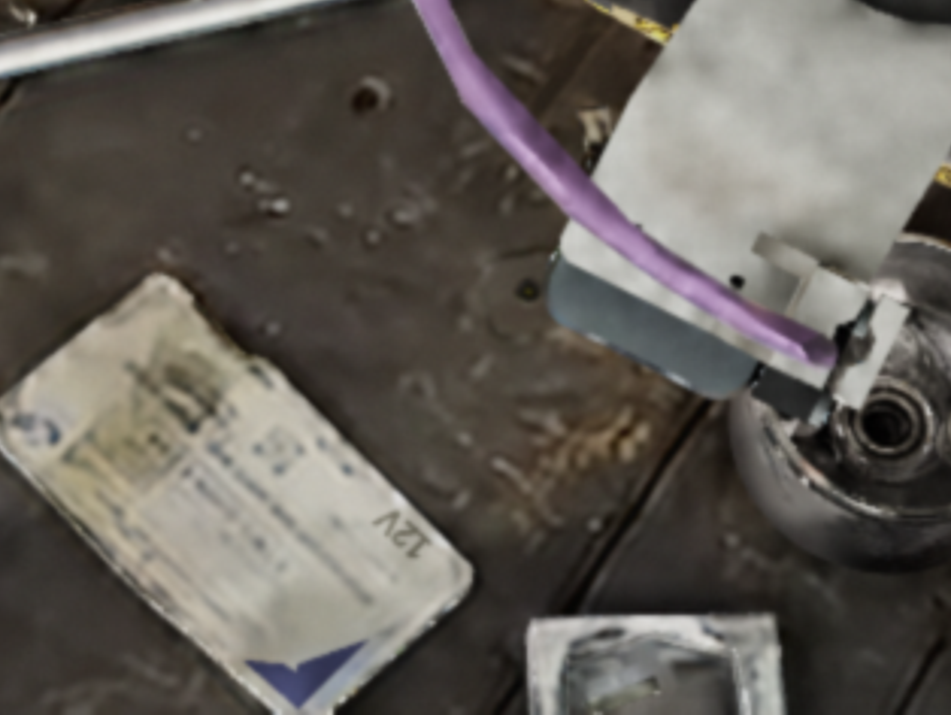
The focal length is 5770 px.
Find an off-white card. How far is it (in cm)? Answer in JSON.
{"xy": [295, 562], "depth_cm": 108.4}
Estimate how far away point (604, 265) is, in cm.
101.1
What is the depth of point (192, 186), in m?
1.12
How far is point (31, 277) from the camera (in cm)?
110.8
